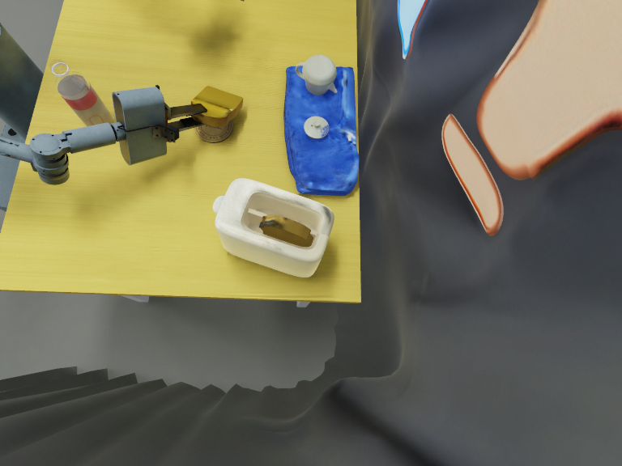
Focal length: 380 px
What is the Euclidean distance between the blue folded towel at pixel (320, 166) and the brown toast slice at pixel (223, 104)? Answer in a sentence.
The distance is about 269 millimetres.

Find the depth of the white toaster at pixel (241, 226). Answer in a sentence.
I'd estimate 717 millimetres.

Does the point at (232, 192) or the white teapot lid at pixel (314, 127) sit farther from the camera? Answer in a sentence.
The white teapot lid at pixel (314, 127) is further.

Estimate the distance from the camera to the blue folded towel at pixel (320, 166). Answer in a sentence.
It's 906 millimetres away.

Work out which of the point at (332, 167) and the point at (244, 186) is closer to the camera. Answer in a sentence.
I'd say the point at (244, 186).

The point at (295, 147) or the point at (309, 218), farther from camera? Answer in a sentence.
The point at (295, 147) is farther.

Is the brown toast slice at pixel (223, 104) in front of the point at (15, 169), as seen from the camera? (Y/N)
Y.

